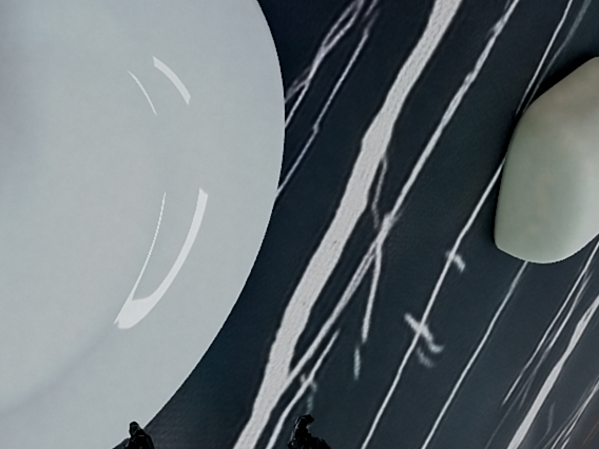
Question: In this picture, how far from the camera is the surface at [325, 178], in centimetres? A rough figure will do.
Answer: Depth: 29 centimetres.

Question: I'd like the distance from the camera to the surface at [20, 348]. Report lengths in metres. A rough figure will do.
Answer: Approximately 0.22 metres.

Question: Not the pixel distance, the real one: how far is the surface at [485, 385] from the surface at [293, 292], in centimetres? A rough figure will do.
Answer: My estimate is 22 centimetres.

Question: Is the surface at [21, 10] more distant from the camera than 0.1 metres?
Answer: Yep.

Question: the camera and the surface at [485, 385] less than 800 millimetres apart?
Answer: Yep.

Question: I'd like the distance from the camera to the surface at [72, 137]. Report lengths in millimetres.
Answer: Looks like 201 millimetres.

